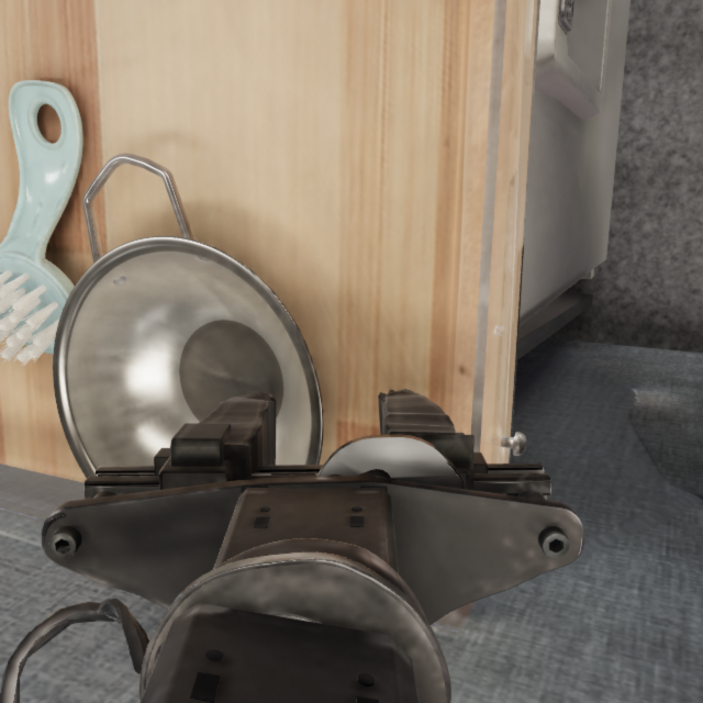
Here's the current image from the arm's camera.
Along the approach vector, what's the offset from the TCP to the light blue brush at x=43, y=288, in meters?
0.055 m forward.
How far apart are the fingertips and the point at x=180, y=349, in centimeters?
approx 7.4 cm
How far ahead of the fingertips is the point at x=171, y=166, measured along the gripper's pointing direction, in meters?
Close to 0.053 m.
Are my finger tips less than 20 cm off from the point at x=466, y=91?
yes
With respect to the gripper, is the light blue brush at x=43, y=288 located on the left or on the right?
Left, I think.
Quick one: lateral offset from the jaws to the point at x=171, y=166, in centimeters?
That's 5.3 cm to the left.
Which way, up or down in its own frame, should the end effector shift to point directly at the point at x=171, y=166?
Move up.
